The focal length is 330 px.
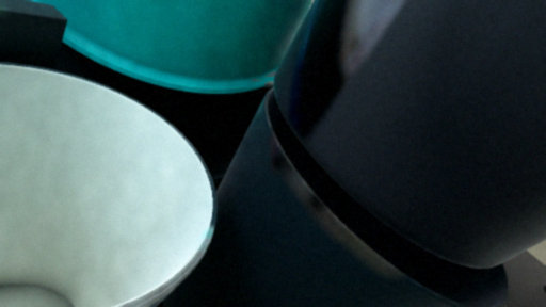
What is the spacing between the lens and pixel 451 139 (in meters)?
0.088

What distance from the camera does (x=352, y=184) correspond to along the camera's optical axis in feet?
0.347

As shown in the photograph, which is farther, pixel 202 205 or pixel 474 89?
pixel 202 205

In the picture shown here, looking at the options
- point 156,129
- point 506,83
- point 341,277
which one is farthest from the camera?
point 156,129

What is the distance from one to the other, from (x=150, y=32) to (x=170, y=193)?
6.9cm

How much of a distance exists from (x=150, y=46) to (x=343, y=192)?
0.147 m

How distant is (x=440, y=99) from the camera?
0.086 meters

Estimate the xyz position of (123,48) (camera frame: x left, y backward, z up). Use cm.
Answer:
(6.6, -14.5, 4.7)

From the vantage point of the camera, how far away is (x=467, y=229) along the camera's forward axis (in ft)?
0.328

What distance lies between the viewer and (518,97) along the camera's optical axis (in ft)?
0.258

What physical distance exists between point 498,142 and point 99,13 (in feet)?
0.495

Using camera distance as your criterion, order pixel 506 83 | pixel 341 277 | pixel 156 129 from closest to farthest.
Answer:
pixel 506 83 → pixel 341 277 → pixel 156 129

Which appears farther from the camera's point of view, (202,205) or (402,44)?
(202,205)

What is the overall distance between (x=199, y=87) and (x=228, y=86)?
0.016m

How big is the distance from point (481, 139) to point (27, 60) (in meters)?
0.148

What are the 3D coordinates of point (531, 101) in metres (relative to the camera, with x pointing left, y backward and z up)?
(-0.062, -0.078, 0.012)

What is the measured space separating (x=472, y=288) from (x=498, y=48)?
4.38 inches

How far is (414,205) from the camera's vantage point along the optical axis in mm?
99

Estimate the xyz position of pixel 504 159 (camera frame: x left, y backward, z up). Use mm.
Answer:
(-61, -86, -2)

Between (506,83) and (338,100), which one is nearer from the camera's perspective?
(506,83)

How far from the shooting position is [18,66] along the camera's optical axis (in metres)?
0.106

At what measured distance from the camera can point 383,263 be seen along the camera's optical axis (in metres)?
0.092

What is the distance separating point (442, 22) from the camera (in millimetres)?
83
